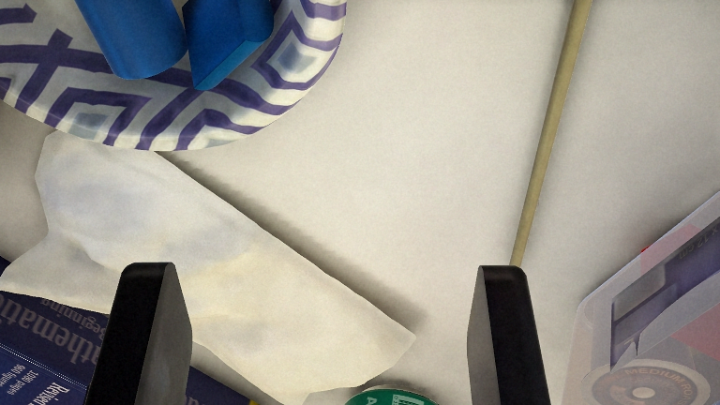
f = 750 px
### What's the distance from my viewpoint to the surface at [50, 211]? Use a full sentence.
The surface at [50, 211] has a depth from the camera of 349 millimeters.

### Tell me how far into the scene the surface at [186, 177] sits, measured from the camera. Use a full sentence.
In this image, the depth of the surface at [186, 177] is roughly 326 millimeters.

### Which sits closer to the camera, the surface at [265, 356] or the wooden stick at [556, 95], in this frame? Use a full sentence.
Comparing how far the surface at [265, 356] and the wooden stick at [556, 95] are from the camera, the nearer is the wooden stick at [556, 95].

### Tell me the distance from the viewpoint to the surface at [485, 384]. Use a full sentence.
The surface at [485, 384] sits 106 millimeters from the camera.

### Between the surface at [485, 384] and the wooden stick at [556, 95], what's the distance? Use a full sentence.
The distance of the surface at [485, 384] from the wooden stick at [556, 95] is about 183 millimeters.

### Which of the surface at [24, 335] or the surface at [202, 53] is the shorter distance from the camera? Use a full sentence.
Looking at the surface at [24, 335] and the surface at [202, 53], what sits nearer the lens is the surface at [202, 53].

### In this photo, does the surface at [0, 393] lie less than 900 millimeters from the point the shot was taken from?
Yes

